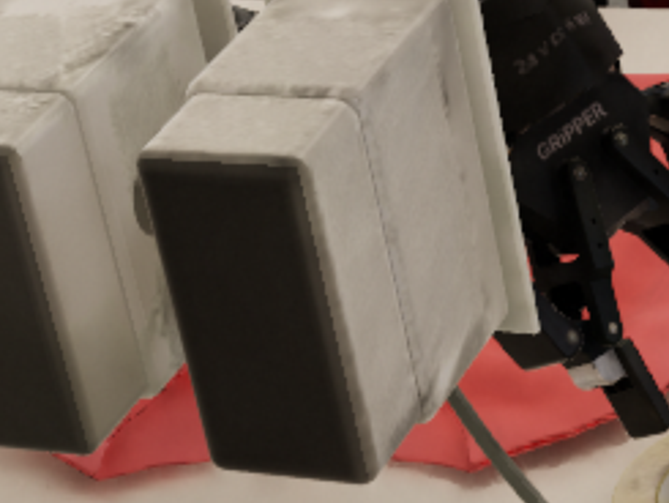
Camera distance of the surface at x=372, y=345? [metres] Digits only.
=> 0.79
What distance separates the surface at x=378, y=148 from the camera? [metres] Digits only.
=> 0.79
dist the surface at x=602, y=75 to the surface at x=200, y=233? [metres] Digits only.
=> 0.36
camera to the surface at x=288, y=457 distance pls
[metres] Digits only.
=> 0.81
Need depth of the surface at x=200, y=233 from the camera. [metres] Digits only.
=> 0.78
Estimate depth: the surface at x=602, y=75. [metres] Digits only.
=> 1.11
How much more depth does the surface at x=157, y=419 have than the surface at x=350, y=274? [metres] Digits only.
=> 0.59
